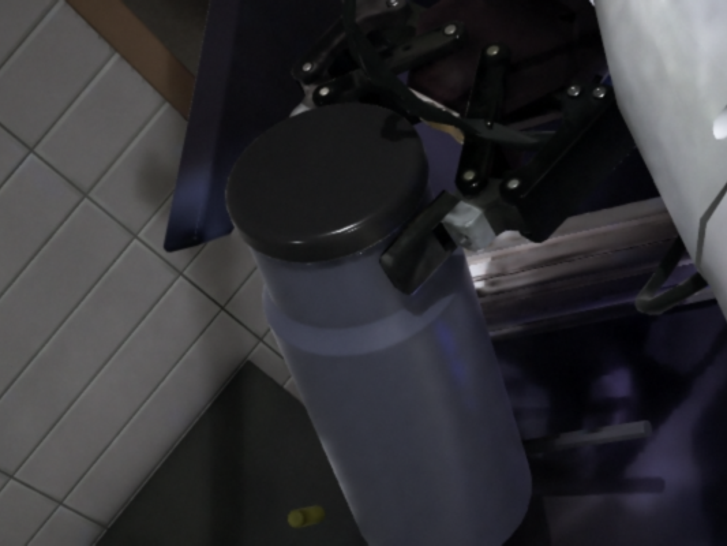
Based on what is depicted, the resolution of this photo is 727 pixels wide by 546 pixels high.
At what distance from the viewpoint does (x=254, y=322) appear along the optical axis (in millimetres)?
1506

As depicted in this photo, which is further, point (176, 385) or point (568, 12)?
point (176, 385)

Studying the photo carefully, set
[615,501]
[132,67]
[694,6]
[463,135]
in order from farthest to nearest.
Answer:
1. [132,67]
2. [615,501]
3. [463,135]
4. [694,6]

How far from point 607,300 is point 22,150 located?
0.576 m

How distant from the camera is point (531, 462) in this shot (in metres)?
0.816

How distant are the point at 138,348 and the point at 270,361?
17.4 centimetres

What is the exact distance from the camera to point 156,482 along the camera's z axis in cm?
149.8

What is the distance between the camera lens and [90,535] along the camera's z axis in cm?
149.8

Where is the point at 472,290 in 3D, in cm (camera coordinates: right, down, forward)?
(4.4, 0.7, 64.1)

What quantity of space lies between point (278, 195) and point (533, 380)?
0.929 ft

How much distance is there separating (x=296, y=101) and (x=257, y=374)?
26.68 inches

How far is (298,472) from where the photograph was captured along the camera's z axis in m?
1.436

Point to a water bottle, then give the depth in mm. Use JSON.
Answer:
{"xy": [373, 356], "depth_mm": 612}

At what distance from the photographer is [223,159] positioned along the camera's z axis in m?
0.761

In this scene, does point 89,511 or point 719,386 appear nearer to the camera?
point 719,386

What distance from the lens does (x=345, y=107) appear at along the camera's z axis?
0.621 meters

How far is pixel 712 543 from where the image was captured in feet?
2.482

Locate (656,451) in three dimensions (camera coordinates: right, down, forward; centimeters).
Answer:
(14.5, 8.8, 78.9)
